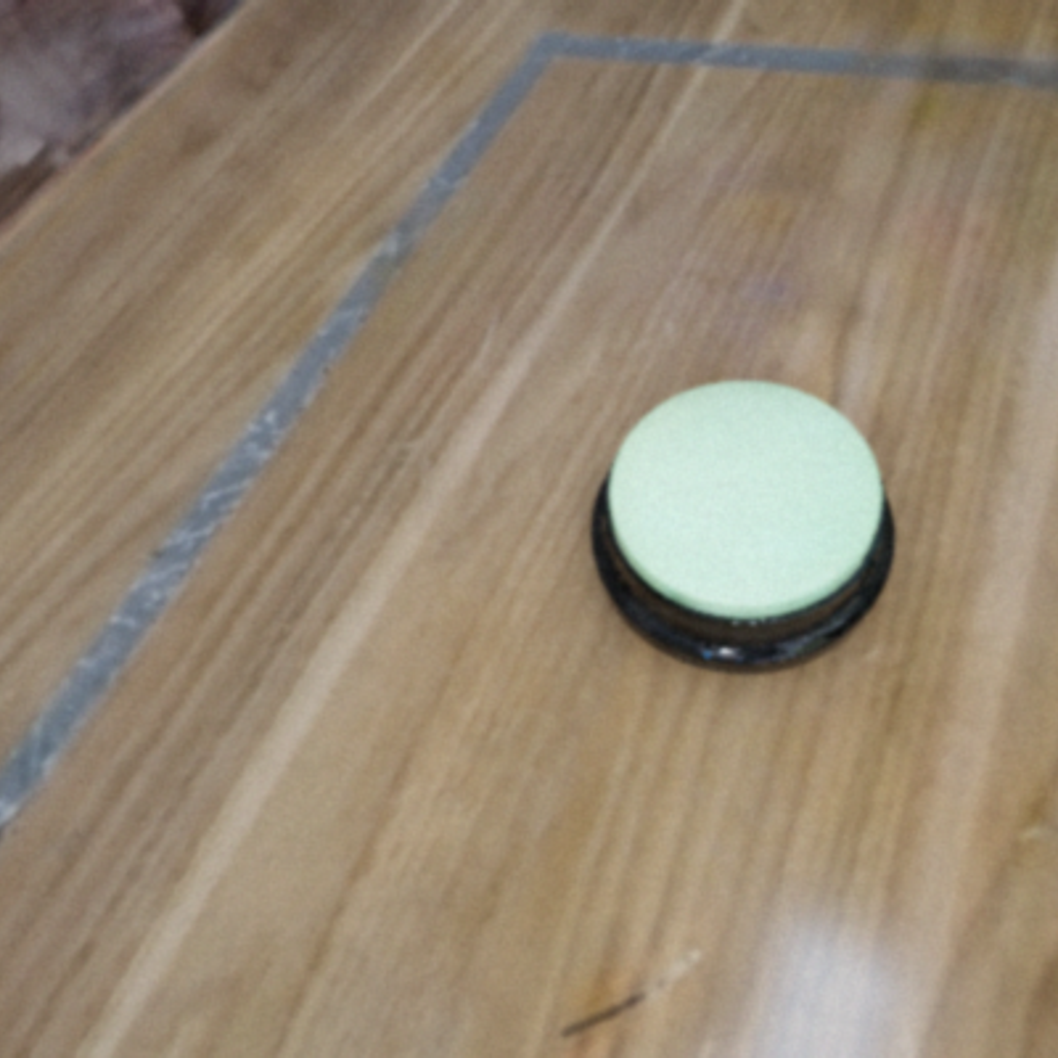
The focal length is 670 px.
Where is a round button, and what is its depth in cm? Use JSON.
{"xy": [765, 530], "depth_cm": 17.3}
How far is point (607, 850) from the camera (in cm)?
17.7
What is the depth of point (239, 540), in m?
0.248
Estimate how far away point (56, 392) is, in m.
0.307
